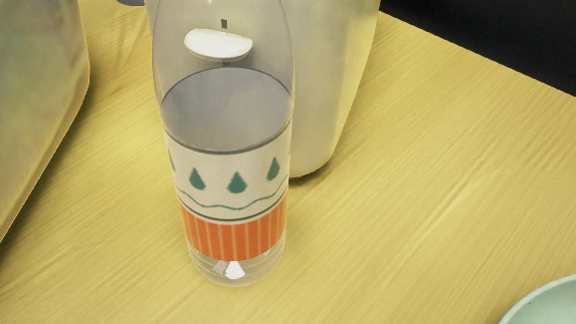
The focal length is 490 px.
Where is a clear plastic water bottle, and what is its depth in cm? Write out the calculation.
Location: (212, 148)
Endpoints: (163, 131), (291, 131)
Apparent size = 291 - 163 = 128 px
Actual size: about 5.8 cm
Depth = focal length * actual size / apparent size = 490 * 5.8 / 128 = 22.2 cm
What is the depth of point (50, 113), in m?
0.337
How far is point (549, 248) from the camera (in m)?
0.321
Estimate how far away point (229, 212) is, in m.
0.241
